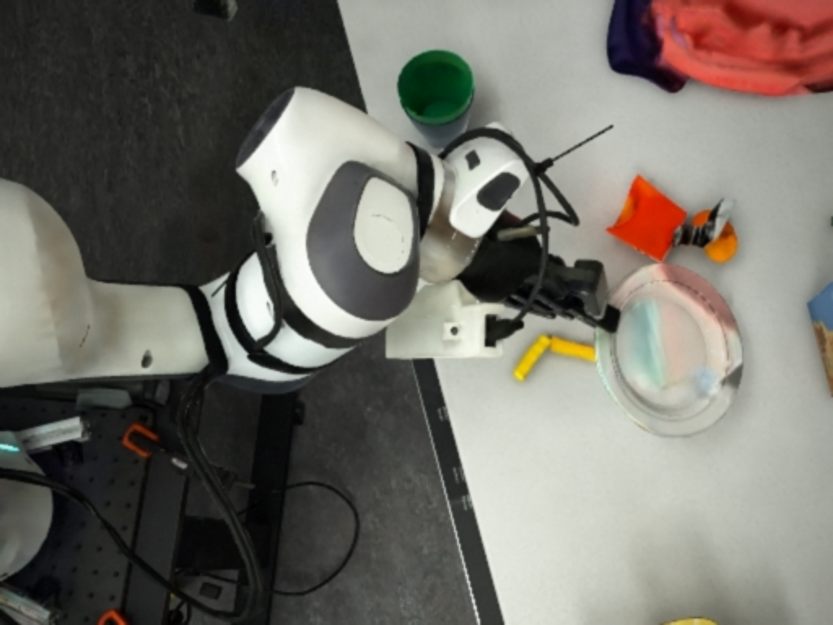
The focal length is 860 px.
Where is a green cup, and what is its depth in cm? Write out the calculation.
Location: (430, 80)
Opposite edges: (396, 87), (473, 87)
Apparent size = 473 - 396 = 77 px
True size ≈ 8.1 cm
Depth = focal length × true size / apparent size = 860 × 8.1 / 77 = 90.5 cm
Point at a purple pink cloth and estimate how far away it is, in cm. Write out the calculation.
Location: (632, 52)
Opposite edges: (608, 62), (663, 39)
Apparent size = √((663 - 608)² + (62 - 39)²) = 60 px
True size ≈ 6.3 cm
Depth = focal length × true size / apparent size = 860 × 6.3 / 60 = 90.3 cm
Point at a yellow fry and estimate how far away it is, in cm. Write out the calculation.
Location: (524, 367)
Opposite edges: (515, 377), (546, 336)
Apparent size = √((546 - 515)² + (377 - 336)²) = 51 px
True size ≈ 5.3 cm
Depth = focal length × true size / apparent size = 860 × 5.3 / 51 = 89.4 cm
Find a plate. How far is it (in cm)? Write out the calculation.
Location: (659, 357)
Opposite edges: (610, 290), (728, 409)
Apparent size = √((728 - 610)² + (409 - 290)²) = 168 px
True size ≈ 16.0 cm
Depth = focal length × true size / apparent size = 860 × 16.0 / 168 = 81.9 cm
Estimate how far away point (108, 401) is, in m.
1.001
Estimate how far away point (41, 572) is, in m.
0.987
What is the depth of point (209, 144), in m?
2.018
